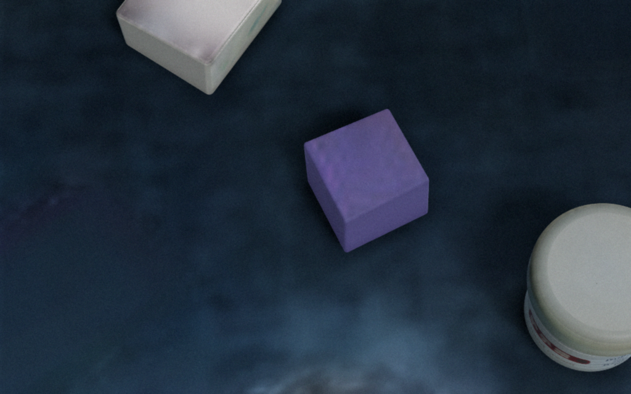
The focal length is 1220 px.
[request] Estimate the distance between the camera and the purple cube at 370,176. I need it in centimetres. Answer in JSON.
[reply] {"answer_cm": 46.5}
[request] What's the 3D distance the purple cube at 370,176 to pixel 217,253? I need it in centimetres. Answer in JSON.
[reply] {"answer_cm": 7.3}
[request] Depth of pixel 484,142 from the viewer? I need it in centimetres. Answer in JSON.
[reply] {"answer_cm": 50.6}
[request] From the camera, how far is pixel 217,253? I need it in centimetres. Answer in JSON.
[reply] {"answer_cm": 49.1}
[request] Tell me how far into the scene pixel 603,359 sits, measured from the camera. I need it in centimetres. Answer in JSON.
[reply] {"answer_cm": 44.9}
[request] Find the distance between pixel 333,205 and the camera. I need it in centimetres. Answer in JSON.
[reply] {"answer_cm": 46.6}
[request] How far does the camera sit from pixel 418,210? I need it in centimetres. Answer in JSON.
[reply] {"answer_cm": 48.6}
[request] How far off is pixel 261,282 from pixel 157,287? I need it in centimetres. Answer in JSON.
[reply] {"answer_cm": 4.2}
